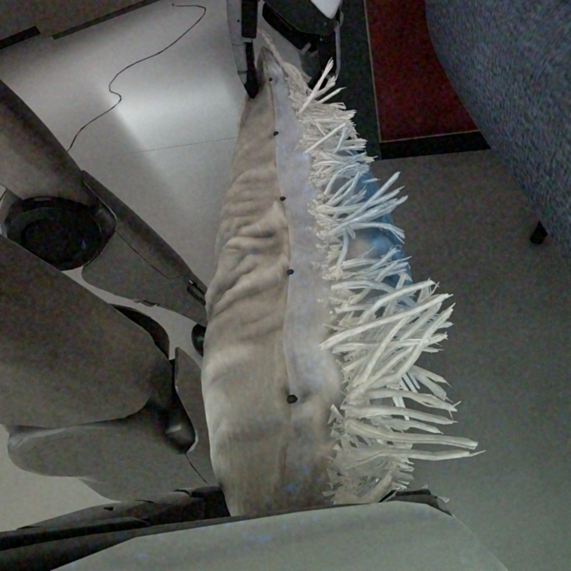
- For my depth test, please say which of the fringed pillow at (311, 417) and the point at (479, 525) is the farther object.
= point at (479, 525)
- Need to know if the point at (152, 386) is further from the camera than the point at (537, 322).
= no
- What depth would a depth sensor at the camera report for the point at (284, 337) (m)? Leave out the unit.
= 0.159
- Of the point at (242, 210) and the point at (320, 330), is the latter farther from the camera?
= no
